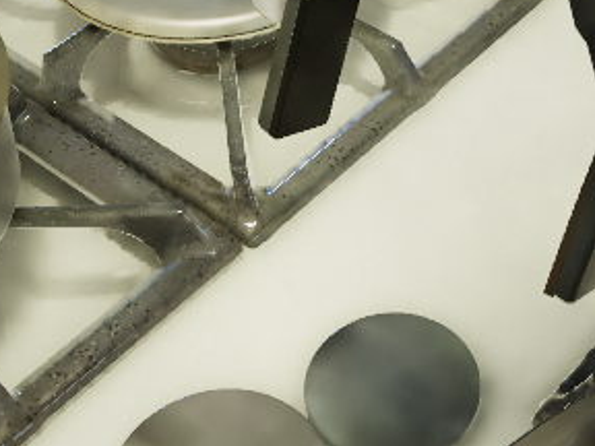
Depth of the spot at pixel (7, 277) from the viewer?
Looks like 56.6 cm.
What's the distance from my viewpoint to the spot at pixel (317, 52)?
Around 30.0 cm.
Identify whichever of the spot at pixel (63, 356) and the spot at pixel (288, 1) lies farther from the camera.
The spot at pixel (63, 356) is further.
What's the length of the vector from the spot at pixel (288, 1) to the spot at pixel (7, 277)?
About 31.0 cm.
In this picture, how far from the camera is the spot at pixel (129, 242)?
Looks like 57.4 cm.
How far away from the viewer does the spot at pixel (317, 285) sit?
The depth is 51.2 cm.
